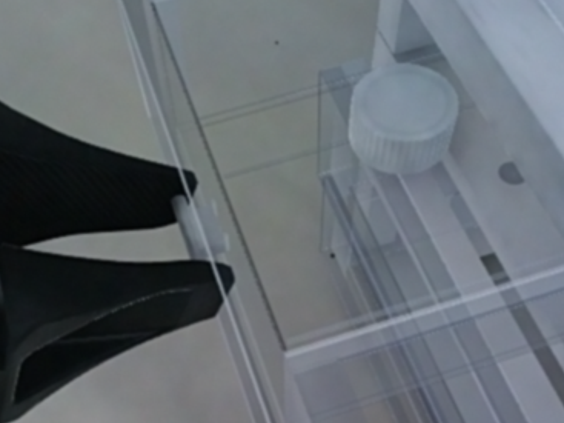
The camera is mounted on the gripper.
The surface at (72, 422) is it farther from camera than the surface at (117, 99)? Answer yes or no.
No.
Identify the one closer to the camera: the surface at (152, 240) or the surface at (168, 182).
The surface at (168, 182).
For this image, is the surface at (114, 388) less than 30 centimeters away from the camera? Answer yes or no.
No.
